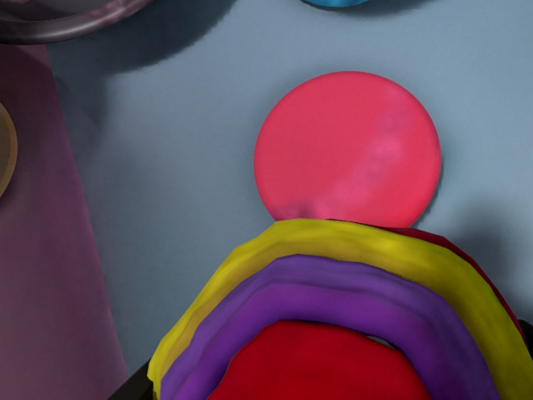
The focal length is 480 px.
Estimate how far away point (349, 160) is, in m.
0.180
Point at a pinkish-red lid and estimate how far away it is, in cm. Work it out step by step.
Pixel: (364, 151)
Edges: (256, 143), (440, 152)
Apparent size = √((440 − 256)² + (152 − 143)²) = 184 px
Physical size ≈ 6.9 cm
Depth = focal length × physical size / apparent size = 480 × 6.9 / 184 = 18.0 cm
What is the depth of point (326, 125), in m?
0.183
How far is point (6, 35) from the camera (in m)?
0.184
